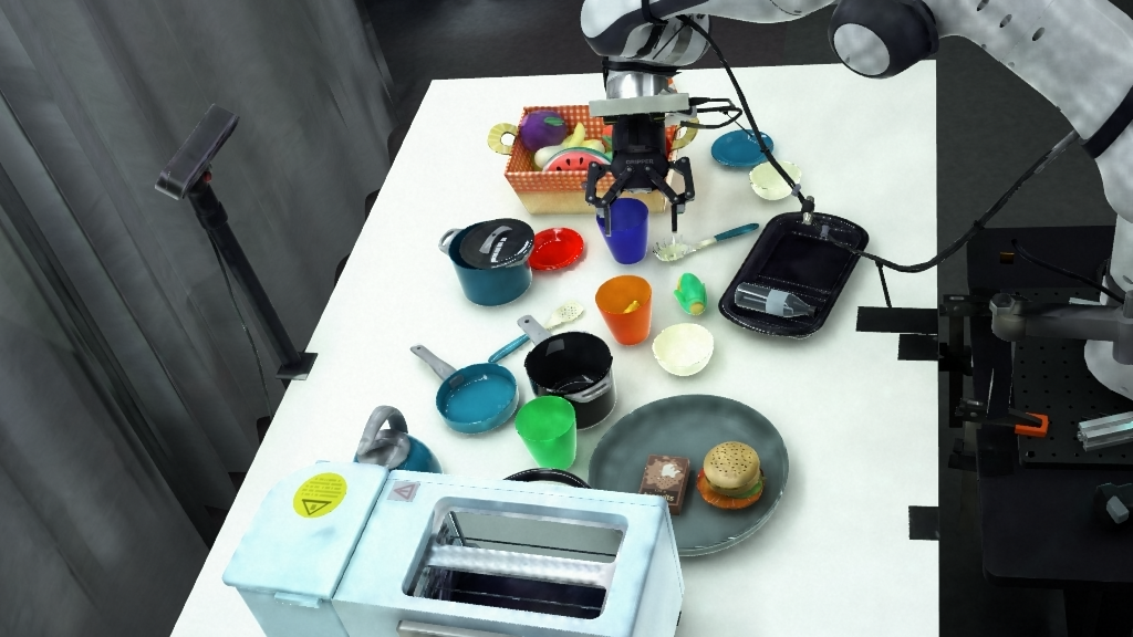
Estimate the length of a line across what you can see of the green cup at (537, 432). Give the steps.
Actual size ≈ 7.7 cm
Edge pixels: (517, 432), (576, 432)
Size in pixels = 576 − 517 = 59 px
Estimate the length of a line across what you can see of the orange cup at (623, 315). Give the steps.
Actual size ≈ 9.7 cm
Edge pixels: (623, 275), (623, 344)
Size in pixels = 344 − 275 = 69 px
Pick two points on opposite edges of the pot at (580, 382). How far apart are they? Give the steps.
Actual size ≈ 13.5 cm
Edge pixels: (563, 332), (578, 429)
Size in pixels = √((578 − 563)² + (429 − 332)²) = 98 px
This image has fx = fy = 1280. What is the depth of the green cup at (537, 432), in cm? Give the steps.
Distance = focal length × actual size ÷ size in pixels = 1280 × 7.7 ÷ 59 = 167.1 cm
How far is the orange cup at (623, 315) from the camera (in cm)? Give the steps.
Distance = focal length × actual size ÷ size in pixels = 1280 × 9.7 ÷ 69 = 179.9 cm
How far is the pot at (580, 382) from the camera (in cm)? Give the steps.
Distance = focal length × actual size ÷ size in pixels = 1280 × 13.5 ÷ 98 = 176.3 cm
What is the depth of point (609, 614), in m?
1.250
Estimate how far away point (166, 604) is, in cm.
241.0
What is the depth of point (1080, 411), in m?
1.545
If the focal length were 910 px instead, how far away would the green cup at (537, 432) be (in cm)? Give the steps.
Distance = focal length × actual size ÷ size in pixels = 910 × 7.7 ÷ 59 = 118.8 cm
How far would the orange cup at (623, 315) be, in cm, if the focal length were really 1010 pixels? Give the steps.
Distance = focal length × actual size ÷ size in pixels = 1010 × 9.7 ÷ 69 = 142.0 cm
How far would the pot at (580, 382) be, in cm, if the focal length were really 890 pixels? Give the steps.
Distance = focal length × actual size ÷ size in pixels = 890 × 13.5 ÷ 98 = 122.6 cm
